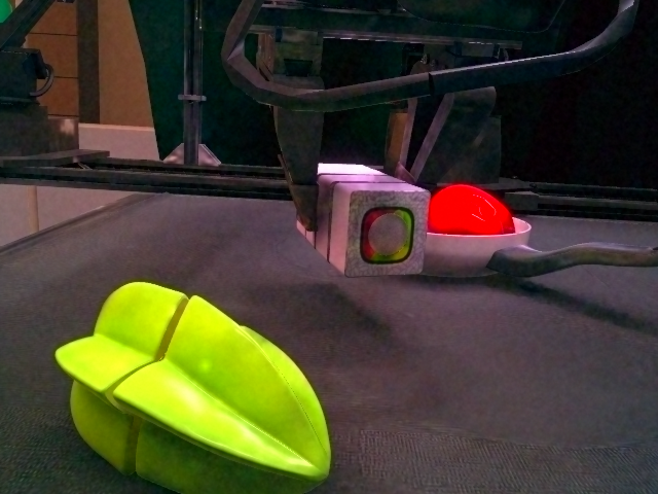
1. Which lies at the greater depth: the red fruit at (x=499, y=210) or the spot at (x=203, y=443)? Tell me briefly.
The red fruit at (x=499, y=210), by depth.
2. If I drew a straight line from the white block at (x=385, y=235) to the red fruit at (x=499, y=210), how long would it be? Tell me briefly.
roughly 0.134 m
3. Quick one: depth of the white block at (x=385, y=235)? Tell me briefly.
It's roughly 0.268 m from the lens.
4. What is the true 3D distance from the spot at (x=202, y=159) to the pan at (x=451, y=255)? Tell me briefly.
0.562 m
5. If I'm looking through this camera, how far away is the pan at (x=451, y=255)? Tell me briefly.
I'd estimate 0.365 m.
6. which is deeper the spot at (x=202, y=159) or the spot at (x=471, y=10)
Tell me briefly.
The spot at (x=202, y=159) is further away.
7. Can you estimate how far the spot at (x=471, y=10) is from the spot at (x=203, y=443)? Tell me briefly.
About 0.128 m.
